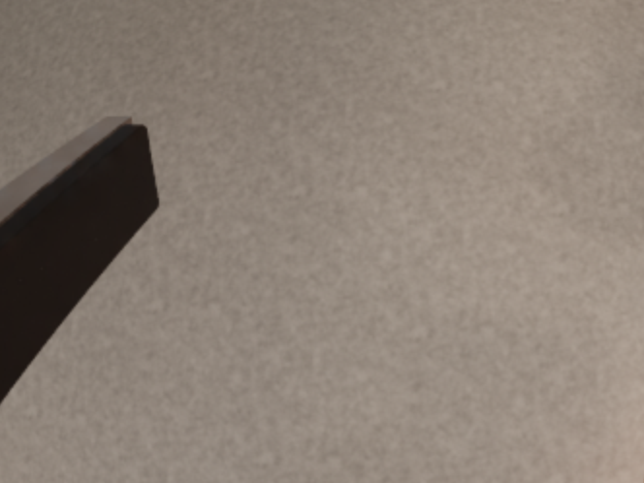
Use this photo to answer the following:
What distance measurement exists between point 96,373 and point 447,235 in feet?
1.347

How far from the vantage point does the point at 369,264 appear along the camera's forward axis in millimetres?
665

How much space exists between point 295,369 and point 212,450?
0.122m

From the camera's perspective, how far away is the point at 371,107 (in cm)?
71.9

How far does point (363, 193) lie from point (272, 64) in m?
0.203

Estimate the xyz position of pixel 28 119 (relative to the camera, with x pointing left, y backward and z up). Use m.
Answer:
(0.399, -0.802, 0.151)

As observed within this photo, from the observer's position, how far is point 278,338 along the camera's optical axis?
0.658m

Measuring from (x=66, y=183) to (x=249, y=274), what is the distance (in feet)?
2.031

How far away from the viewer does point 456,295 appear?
639mm

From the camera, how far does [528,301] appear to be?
624 mm

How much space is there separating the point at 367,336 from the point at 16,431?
1.388ft

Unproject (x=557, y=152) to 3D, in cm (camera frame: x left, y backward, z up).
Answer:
(-25.5, -66.5, 9.6)

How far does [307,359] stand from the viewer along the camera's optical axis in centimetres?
64.7

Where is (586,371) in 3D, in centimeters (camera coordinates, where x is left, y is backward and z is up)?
(-25.6, -59.2, -13.3)

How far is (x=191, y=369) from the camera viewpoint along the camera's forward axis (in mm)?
665

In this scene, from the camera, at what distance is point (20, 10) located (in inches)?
34.29

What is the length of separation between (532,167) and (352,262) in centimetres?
21.9

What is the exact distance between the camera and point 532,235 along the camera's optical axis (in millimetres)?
643
